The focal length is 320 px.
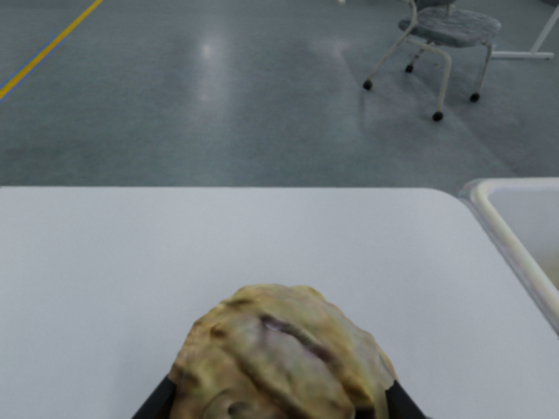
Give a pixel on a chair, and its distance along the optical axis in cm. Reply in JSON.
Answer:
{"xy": [406, 1], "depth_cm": 158.8}

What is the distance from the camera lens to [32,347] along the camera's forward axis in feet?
0.621

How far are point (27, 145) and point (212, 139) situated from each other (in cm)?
83.0

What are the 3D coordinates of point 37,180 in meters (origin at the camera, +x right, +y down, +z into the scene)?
(-0.996, -0.120, 1.321)

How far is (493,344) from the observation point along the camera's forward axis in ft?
0.696

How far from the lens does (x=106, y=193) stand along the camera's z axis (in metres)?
0.278

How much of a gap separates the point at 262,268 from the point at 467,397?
5.86 inches

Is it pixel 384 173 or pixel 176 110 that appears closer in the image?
pixel 384 173

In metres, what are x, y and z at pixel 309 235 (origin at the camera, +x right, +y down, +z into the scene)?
(0.025, 0.021, 0.264)

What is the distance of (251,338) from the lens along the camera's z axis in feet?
0.283

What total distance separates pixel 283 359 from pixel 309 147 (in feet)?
5.218

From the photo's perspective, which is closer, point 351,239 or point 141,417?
point 141,417

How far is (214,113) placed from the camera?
5.804ft

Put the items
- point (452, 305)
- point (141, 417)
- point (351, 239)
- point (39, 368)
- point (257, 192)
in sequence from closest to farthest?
point (141, 417), point (39, 368), point (452, 305), point (351, 239), point (257, 192)

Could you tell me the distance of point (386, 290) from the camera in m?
0.234

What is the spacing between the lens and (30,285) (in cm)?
21.5

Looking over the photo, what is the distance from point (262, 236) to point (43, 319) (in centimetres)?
15.4

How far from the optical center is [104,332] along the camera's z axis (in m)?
0.199
